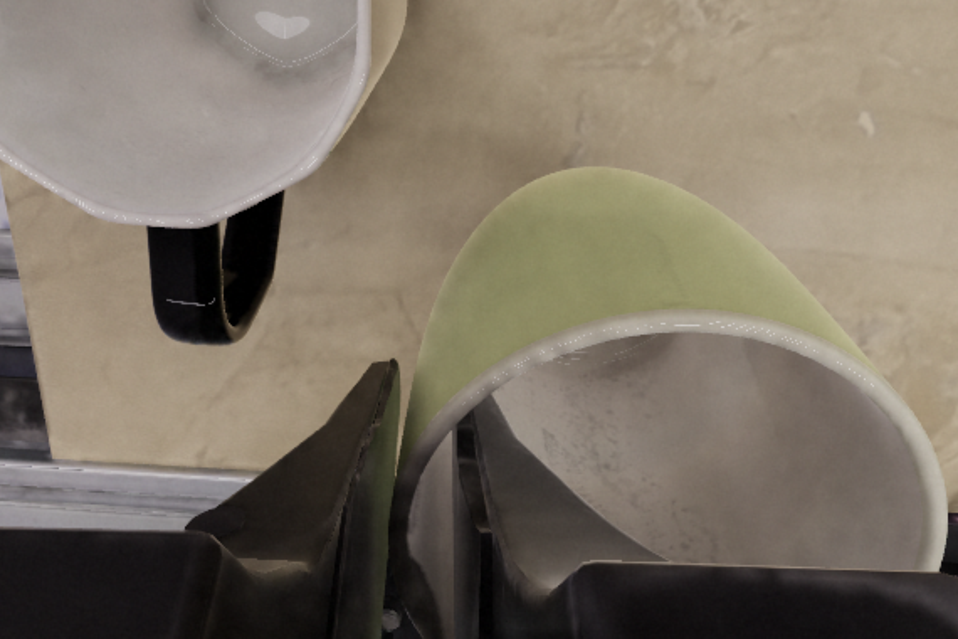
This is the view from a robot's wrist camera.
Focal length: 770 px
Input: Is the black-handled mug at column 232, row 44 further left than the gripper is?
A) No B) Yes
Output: B)
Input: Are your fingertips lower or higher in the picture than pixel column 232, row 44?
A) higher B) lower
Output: B)
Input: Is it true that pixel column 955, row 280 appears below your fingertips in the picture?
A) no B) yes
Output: A)
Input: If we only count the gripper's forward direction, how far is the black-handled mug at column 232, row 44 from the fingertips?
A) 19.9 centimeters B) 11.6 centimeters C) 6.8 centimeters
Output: B)
